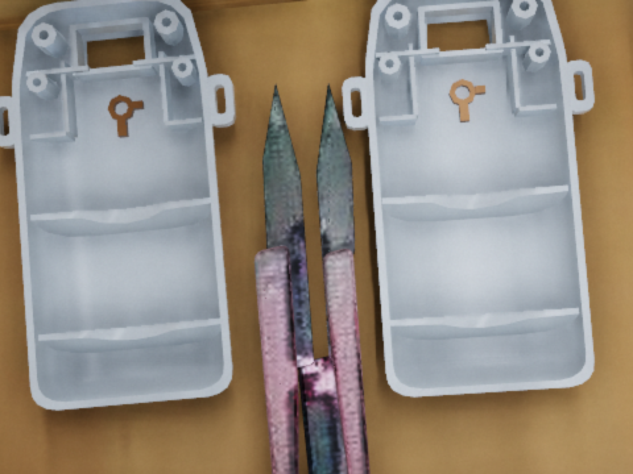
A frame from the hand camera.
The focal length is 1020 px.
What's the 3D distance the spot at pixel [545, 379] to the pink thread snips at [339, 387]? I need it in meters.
0.043 meters
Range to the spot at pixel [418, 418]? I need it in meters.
0.223 meters
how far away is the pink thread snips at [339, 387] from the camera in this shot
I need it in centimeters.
21.7 centimeters
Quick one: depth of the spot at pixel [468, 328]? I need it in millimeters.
217 millimeters
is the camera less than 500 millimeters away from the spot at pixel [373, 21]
yes
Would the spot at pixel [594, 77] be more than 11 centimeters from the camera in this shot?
yes
